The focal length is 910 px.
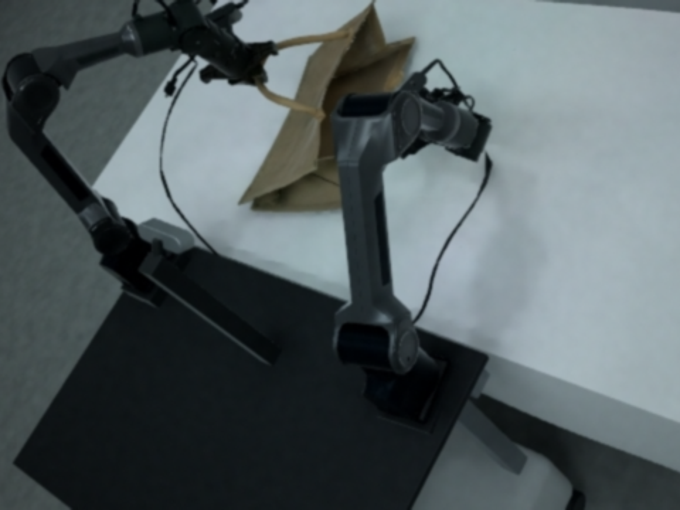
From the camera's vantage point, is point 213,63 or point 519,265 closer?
point 519,265

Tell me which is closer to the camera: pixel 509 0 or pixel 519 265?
pixel 519 265

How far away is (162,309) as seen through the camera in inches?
62.73

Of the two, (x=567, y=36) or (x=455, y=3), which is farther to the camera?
(x=455, y=3)

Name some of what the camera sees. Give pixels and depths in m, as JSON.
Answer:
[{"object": "brown bag", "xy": [369, 67], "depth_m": 1.750}]

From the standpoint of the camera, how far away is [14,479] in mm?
2785

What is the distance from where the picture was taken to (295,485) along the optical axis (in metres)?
1.271

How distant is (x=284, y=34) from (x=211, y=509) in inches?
41.69

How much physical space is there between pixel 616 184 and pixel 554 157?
121 millimetres

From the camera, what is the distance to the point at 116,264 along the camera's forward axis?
1.540 meters

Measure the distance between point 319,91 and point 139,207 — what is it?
0.473m

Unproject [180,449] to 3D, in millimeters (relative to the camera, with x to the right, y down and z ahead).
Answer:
(-247, 302, 1409)

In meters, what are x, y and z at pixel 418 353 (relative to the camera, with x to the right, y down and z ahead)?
(0.102, 0.128, 1.175)

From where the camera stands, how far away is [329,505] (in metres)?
1.228

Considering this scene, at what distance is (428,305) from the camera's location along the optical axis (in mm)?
1407

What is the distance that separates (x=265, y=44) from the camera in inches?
59.93

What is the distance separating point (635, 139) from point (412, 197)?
0.372 metres

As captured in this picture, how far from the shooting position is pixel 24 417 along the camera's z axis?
9.540 feet
